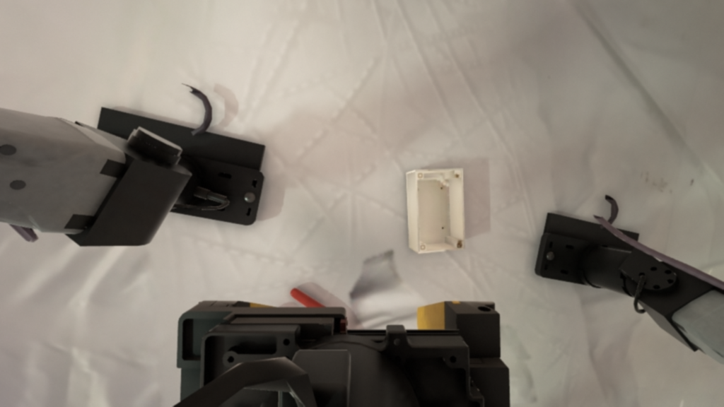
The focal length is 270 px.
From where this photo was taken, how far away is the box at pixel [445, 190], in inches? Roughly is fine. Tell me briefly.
That's 16 inches.
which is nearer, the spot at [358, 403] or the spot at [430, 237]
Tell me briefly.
Closer: the spot at [358, 403]
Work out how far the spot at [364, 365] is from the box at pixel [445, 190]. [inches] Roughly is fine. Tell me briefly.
Around 13 inches.
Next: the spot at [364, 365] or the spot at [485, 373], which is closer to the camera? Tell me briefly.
It's the spot at [364, 365].
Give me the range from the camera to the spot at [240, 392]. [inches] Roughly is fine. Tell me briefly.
4 inches from the camera.
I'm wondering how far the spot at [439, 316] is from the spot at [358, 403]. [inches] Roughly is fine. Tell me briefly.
Somewhere around 4 inches.
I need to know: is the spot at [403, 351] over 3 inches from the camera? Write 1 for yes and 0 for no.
1
